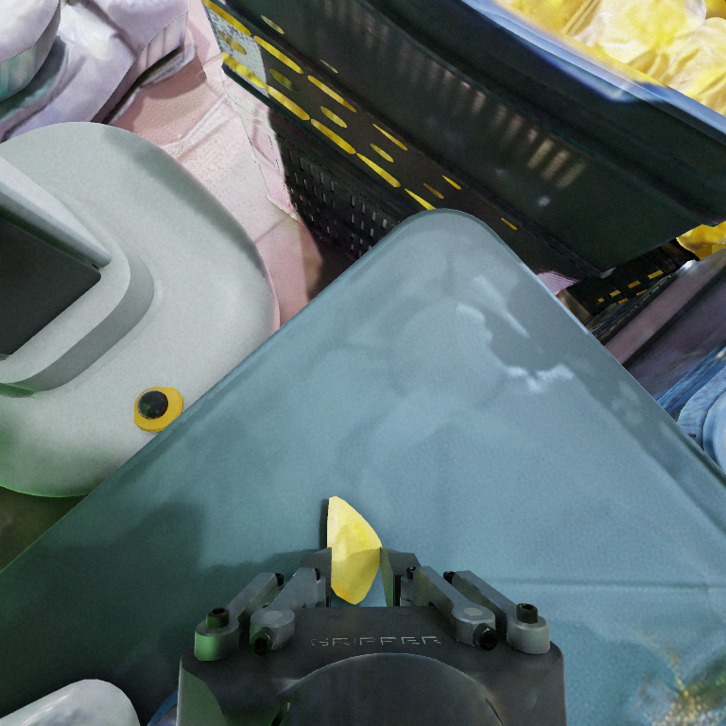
- I'd like to know the distance between the flat yellow slice near (349, 544) and the crate near (339, 199).
- around 619 millimetres
- Estimate how far from the lens the spot at pixel (316, 544) is.
- around 224 millimetres
- how far is it the spot at pixel (316, 544) to the spot at pixel (628, 388)
- around 200 millimetres
